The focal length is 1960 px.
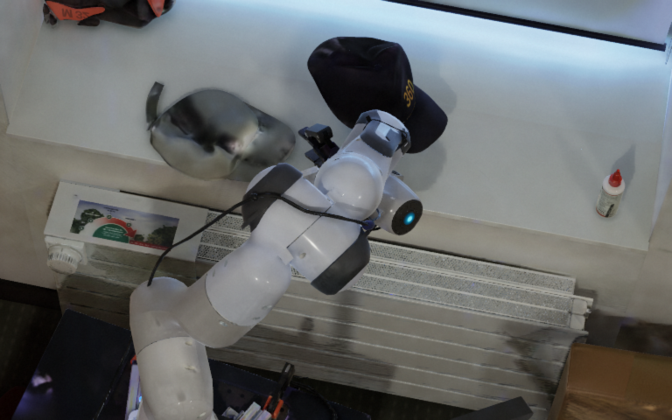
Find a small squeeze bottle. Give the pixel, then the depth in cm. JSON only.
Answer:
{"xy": [608, 198], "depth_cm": 360.4}

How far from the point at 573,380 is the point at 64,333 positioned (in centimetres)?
93.8

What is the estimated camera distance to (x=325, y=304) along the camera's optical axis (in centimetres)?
384.7

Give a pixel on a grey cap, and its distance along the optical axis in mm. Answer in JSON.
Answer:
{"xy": [195, 124], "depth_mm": 3721}

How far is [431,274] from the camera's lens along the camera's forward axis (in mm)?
3797

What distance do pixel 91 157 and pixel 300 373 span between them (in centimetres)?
69.9

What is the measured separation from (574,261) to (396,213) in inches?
22.63

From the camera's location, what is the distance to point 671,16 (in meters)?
3.712

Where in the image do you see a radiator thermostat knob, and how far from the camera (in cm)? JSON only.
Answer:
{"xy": [60, 256], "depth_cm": 380.6}

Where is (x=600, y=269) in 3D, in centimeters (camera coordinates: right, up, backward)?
(51.0, -11.4, -377.0)

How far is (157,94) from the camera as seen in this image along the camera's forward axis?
3.760 meters

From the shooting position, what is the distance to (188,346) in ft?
10.052

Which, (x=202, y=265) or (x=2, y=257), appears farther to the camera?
(x=2, y=257)

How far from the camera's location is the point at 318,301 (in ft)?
12.607

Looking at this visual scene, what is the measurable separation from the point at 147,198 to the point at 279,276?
100.4cm

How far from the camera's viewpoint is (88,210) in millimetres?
3842

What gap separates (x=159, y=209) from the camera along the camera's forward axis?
3.849m

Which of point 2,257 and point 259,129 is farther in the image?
point 2,257

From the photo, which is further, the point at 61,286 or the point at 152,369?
the point at 61,286

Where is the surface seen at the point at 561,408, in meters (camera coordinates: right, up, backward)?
(0.423, -0.372, -3.672)
